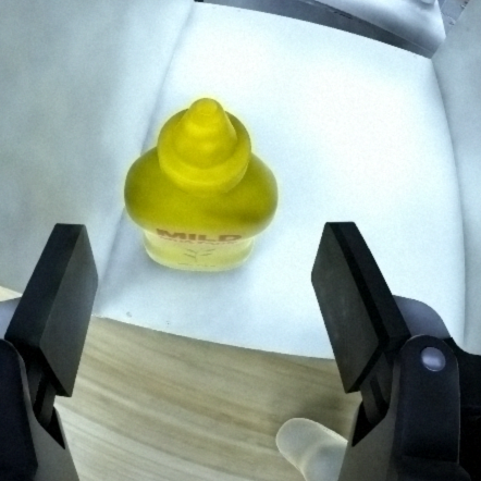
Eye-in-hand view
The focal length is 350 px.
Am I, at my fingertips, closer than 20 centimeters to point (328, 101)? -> No
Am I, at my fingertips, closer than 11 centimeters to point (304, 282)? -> No
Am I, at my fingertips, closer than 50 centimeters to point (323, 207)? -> Yes
